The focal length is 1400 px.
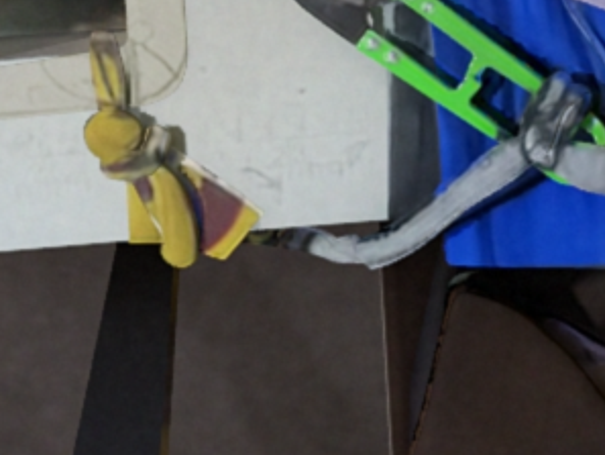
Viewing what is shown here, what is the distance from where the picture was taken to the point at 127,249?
97.6 cm

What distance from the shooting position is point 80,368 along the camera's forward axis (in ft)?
4.035

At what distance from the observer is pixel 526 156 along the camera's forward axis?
0.406 meters

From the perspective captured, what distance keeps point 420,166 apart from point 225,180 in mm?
60

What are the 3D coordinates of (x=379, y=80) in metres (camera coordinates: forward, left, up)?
(0.420, -0.023, 0.044)

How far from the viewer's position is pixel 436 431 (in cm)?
62.6

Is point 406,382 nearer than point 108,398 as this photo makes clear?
No

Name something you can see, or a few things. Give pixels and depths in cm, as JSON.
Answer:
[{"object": "grey knotted cord", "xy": [506, 160], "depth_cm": 40.8}, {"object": "green handled thread snips", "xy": [331, 1], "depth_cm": 40.8}]

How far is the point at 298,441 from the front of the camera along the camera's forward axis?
1.264 metres

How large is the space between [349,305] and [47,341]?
266 mm

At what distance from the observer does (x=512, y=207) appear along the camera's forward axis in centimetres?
42.7

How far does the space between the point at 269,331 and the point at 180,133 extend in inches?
32.29

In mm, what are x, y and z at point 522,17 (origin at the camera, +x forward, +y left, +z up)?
(412, -65, 62)

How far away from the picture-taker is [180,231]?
421 millimetres

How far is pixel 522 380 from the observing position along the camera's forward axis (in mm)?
635

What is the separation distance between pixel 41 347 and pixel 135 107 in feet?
2.746

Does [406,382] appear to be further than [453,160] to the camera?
Yes
